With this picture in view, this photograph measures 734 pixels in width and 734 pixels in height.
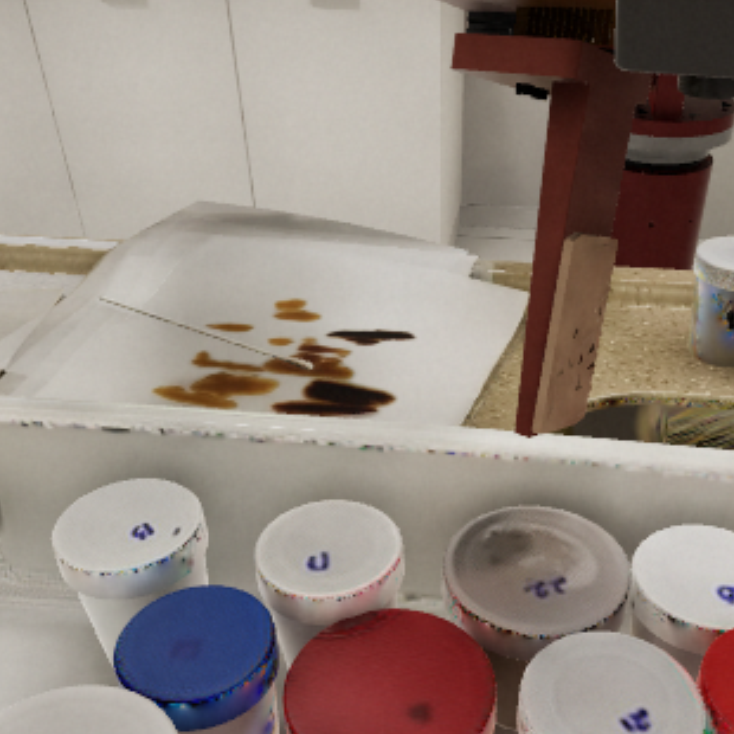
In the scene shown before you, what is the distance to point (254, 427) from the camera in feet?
0.931

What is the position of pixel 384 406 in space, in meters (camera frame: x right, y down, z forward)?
(0.009, 0.019, 0.405)

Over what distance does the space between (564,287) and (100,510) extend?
16.3cm

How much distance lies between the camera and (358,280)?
49.7 cm

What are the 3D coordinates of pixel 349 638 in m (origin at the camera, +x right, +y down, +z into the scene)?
(-0.005, 0.072, 0.228)

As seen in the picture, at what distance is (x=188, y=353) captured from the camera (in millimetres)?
451

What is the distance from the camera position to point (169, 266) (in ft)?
1.710

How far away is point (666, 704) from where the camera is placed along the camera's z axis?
189 millimetres

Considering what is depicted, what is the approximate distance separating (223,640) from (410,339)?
256mm

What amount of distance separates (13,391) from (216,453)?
7.34 inches

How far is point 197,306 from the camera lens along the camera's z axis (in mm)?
495

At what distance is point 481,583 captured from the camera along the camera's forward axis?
234 millimetres

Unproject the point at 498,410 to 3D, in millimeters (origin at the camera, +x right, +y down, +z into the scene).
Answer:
(61, 21, 402)

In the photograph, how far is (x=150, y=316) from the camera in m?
0.486

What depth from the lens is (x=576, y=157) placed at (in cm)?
16.4
